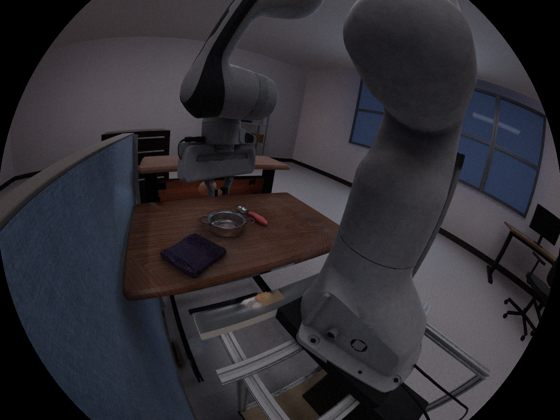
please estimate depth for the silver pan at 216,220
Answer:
52.7cm
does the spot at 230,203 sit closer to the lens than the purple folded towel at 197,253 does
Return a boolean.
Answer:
False
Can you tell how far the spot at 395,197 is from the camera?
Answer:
14.8cm
